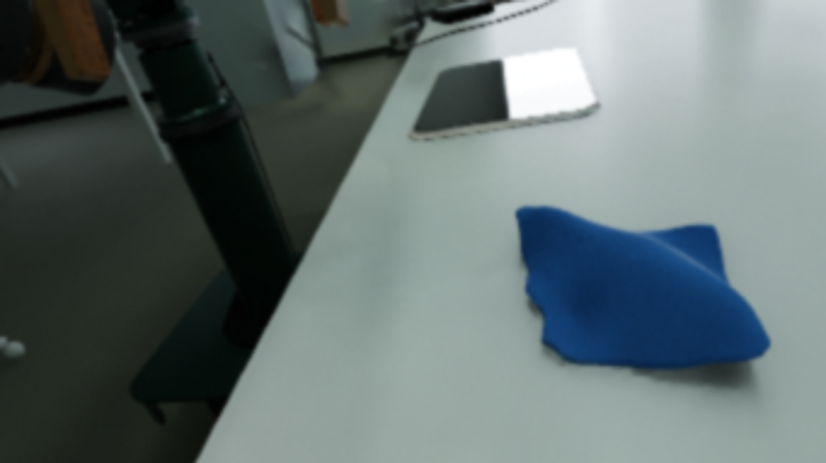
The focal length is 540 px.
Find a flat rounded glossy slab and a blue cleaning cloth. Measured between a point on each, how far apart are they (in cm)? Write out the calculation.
Flat rounded glossy slab: pixel (500, 105), depth: about 49.5 cm
Blue cleaning cloth: pixel (664, 318), depth: about 19.6 cm
Difference in the image plane: about 16.8 cm
Depth difference = 49.5 - 19.6 = 29.9 cm
Distance = sqrt(difference in the image plane^2 + depth difference^2) = sqrt(16.8^2 + 29.9^2) = 34.3 cm
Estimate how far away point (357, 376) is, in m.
0.231
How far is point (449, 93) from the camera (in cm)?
56.3
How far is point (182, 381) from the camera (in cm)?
104.1
